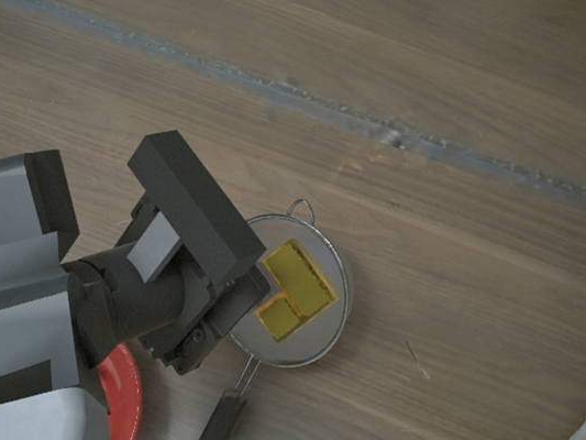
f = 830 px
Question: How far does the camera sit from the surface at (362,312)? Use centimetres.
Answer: 74.1

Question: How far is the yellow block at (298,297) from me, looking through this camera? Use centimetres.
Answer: 69.2

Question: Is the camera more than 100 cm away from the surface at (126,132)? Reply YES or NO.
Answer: NO

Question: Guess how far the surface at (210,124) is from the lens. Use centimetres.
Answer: 81.0

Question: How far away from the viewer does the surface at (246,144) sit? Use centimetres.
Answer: 80.2

